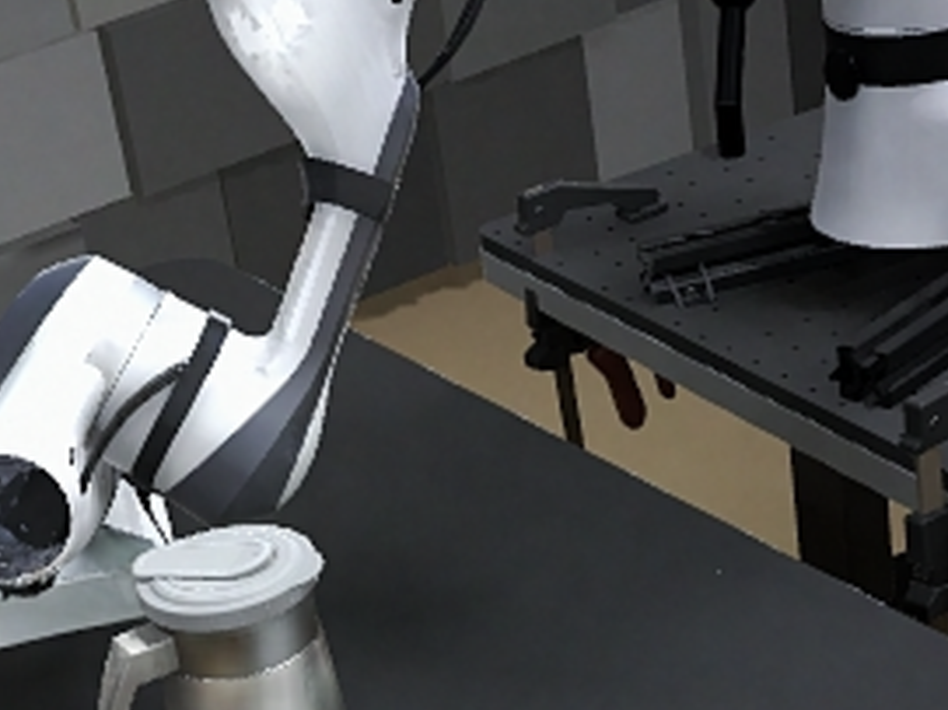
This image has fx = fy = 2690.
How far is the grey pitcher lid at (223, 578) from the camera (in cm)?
127.2
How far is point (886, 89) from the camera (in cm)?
170.9
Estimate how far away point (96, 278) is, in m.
1.434
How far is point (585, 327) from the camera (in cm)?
194.3
